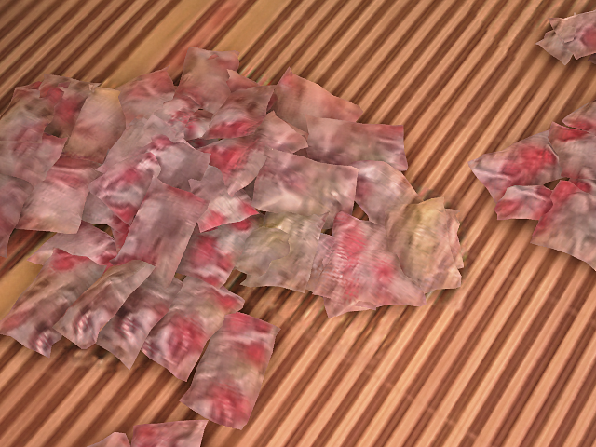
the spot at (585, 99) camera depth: 47.4 cm
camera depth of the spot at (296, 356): 40.4 cm
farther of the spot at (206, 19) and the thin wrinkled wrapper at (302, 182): the spot at (206, 19)
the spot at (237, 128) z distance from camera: 43.3 cm
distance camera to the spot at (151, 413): 39.1 cm
